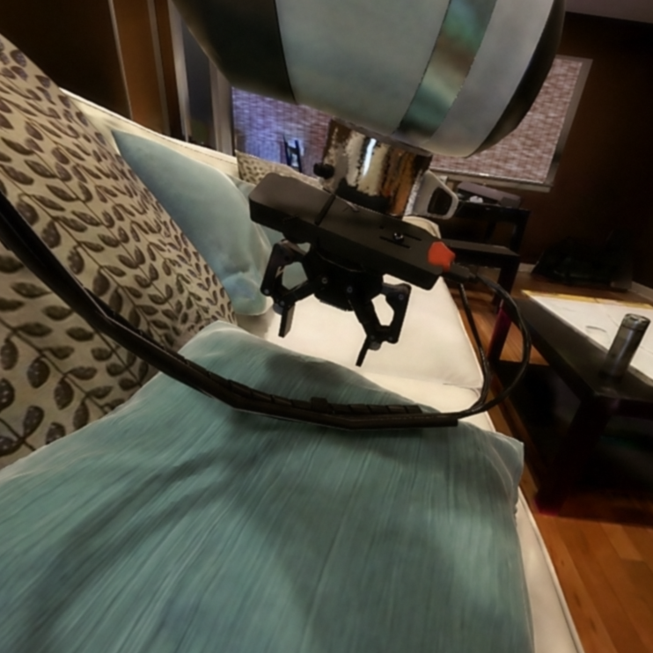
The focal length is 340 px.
Tell me the distance from the viewpoint to point (540, 557). Spell it out.
=> two hundred ninety-seven millimetres
Report the depth value at point (405, 83). Spell it out.
=> one hundred sixty-three millimetres
Need to know if point (469, 392) is further from the camera than point (435, 577). Reply YES or NO.
=> YES
Depth to point (572, 492), please. Spell it out.
=> nine hundred twenty-six millimetres
What is the distance between the camera and point (6, 84)? Spell it out.
=> three hundred sixty-six millimetres
